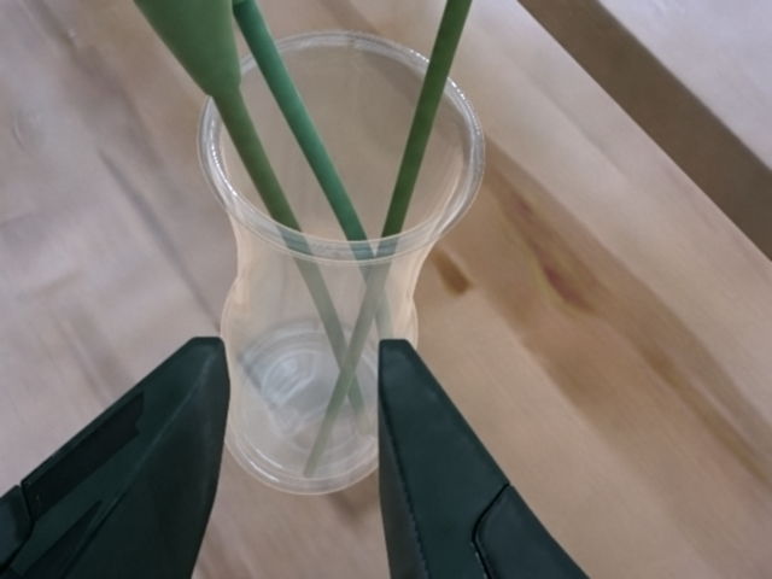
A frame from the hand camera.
Is the spot at (589,433) beyond where the jaws end up after a 20 cm advance along their pointing direction?
No

Is the spot at (5,426) beyond where the jaws end up after a 6.6 cm advance along their pointing direction?
Yes

Is the spot at (237,103) beyond where the jaws end up after a 1 cm advance along their pointing direction?
Yes

which way to nudge the arm for the spot at (5,426), left or right
Left

How far to the left or right of where the gripper is pointing is the spot at (589,433)?
8.1 cm to the right

Check: the spot at (237,103) lies to the left of the end effector?
Yes

